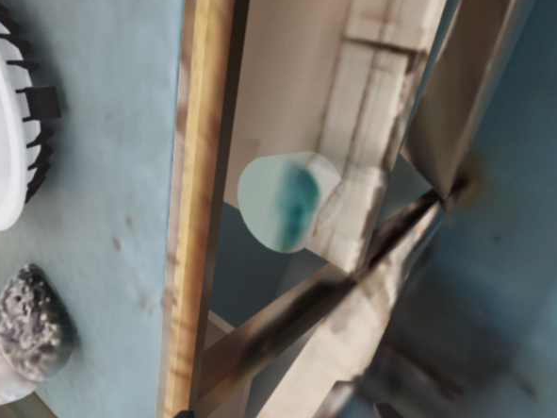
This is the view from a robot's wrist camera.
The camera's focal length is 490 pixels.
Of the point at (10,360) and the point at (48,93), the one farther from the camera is the point at (10,360).
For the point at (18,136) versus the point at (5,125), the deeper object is the point at (5,125).
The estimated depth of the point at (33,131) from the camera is 10.7 in.
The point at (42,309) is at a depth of 13.7 in.
